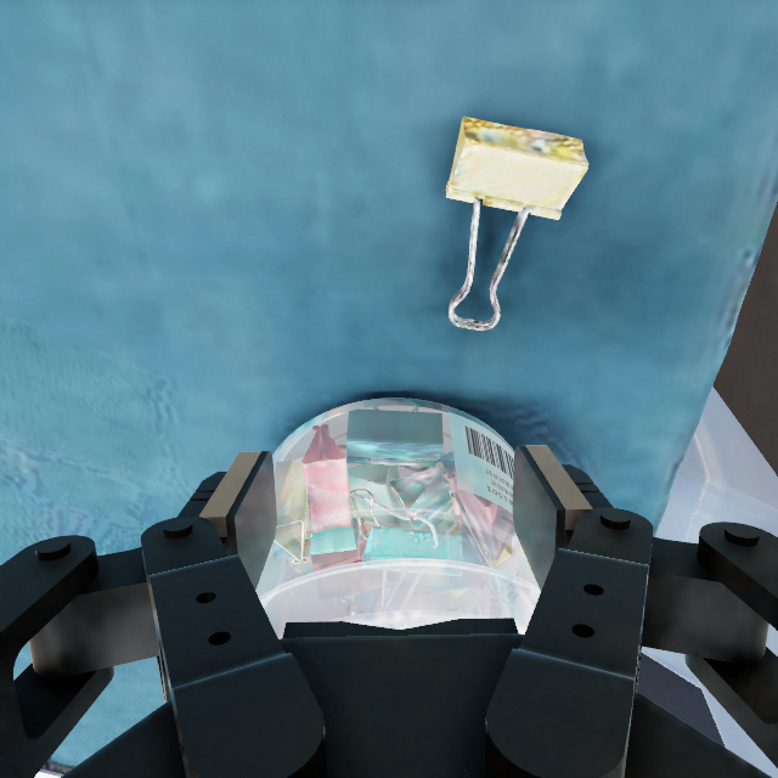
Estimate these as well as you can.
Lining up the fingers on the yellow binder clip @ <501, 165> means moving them 3 cm to the right and 7 cm up.
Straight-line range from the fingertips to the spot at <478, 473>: 5 cm.
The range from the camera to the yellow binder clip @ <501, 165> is 16 cm.
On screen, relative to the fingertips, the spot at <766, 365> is higher.
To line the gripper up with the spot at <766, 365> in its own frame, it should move 27 cm to the right and 4 cm down.
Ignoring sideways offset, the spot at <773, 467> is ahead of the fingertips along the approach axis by 27 cm.
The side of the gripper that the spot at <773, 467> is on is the right.
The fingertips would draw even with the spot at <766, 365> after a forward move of 30 cm.
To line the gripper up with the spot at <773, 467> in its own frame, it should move 26 cm to the right and 11 cm down.
